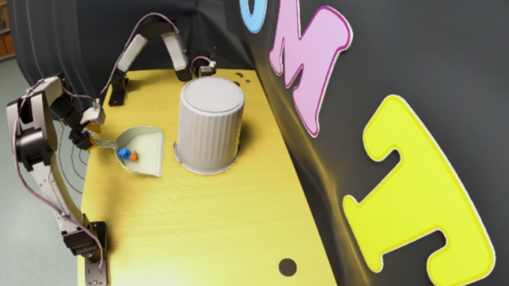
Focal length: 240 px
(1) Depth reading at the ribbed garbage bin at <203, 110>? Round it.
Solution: roughly 62 cm
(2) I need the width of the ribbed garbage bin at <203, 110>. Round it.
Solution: roughly 20 cm
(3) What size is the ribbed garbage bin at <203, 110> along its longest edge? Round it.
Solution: roughly 33 cm
